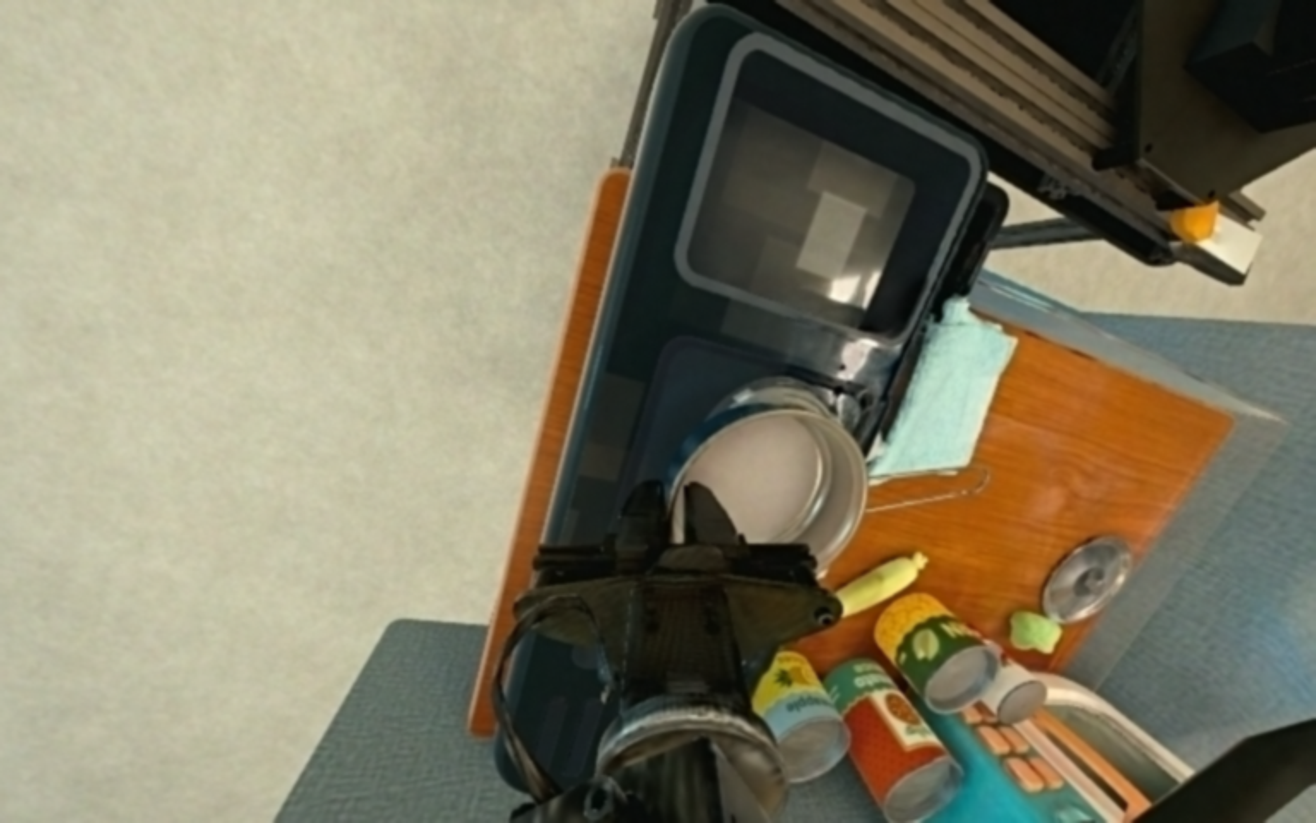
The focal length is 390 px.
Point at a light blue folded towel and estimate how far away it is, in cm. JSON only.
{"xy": [919, 429], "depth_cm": 27.0}
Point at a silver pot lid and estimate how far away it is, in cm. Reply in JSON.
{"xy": [1071, 599], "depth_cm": 37.8}
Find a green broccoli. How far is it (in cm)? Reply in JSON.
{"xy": [1034, 636], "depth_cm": 35.2}
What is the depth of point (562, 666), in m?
0.24
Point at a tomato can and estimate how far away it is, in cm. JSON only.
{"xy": [886, 767], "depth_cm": 28.3}
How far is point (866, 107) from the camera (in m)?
0.18
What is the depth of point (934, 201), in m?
0.21
